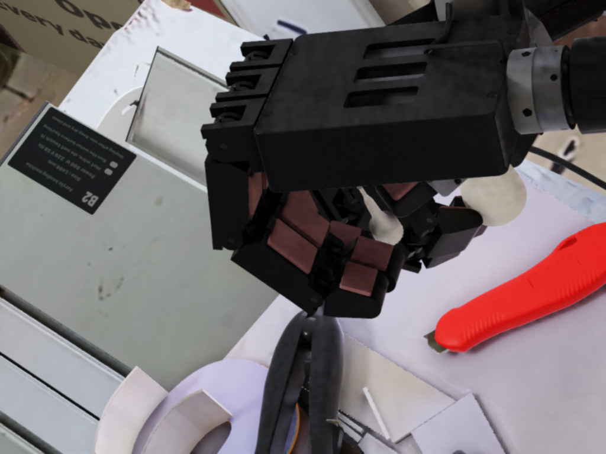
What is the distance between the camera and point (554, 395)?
Maybe 1.72 meters.
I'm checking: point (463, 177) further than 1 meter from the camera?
Yes.
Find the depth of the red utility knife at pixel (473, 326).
It's roughly 1.75 meters from the lens.
